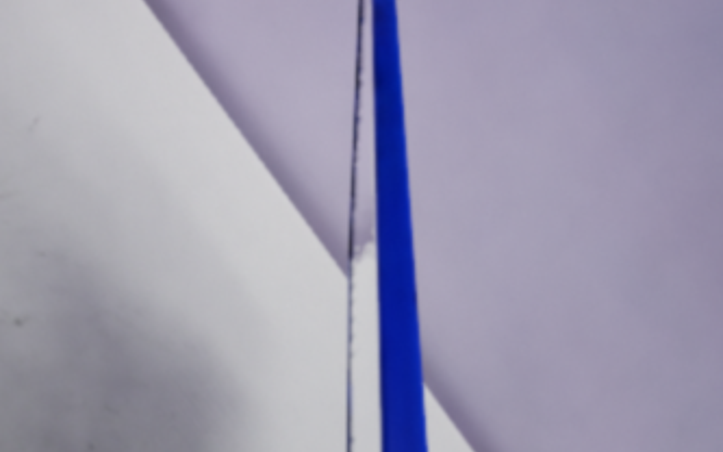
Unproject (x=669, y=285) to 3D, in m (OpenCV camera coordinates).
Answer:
(0.211, 0.041, 0.576)

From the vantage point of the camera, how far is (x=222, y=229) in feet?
1.82

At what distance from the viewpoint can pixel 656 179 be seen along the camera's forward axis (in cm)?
56.1

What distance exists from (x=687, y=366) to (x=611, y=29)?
23.8 centimetres

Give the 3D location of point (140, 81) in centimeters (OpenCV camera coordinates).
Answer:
(-15.3, -10.0, 57.6)

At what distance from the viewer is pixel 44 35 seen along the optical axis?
522 mm

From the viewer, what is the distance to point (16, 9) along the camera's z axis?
51.4 centimetres

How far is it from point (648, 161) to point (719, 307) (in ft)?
0.36

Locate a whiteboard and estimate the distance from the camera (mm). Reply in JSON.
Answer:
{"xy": [394, 442], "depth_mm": 101}

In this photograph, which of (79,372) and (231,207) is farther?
(231,207)

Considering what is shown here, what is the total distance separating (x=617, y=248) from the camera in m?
0.58

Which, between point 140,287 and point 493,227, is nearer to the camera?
point 140,287

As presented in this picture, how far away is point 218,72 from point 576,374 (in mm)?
355

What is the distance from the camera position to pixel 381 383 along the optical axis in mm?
109

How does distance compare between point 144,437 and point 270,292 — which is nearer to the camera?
point 144,437

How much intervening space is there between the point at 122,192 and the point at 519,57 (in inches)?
10.89

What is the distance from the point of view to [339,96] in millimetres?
622

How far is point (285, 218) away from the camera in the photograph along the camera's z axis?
62.4 cm
